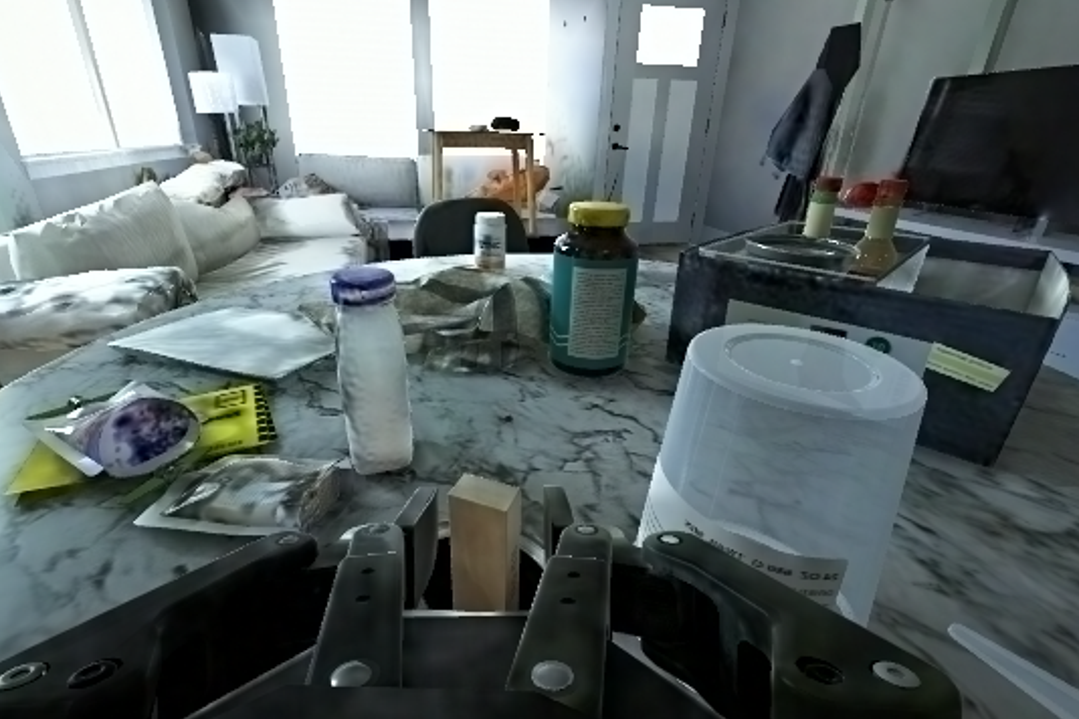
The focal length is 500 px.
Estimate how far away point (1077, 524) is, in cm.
31.9
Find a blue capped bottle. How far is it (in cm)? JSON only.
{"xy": [384, 445], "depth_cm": 33.8}
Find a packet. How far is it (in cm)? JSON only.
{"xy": [267, 489], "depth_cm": 29.9}
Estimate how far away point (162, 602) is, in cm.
8.7
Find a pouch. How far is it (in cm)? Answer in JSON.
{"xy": [118, 431], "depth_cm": 33.5}
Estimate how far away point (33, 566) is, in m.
0.275
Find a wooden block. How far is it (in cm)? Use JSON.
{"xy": [485, 590], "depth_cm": 20.4}
